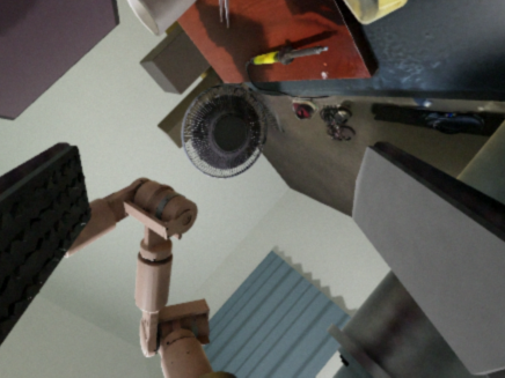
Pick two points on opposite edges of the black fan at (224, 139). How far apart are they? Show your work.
Actual size ≈ 37.4 cm
Edge pixels: (219, 84), (229, 177)
Size in the image = √((229 - 219)² + (177 - 84)²) = 94 px
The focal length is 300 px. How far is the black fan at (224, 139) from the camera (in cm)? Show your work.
Depth = focal length × actual size / size in the image = 300 × 37.4 / 94 = 119.4 cm
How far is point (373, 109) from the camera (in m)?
1.587
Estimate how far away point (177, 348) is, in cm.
61.3
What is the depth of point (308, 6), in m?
0.349
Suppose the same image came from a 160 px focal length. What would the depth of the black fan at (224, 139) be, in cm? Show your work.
Depth = focal length × actual size / size in the image = 160 × 37.4 / 94 = 63.7 cm
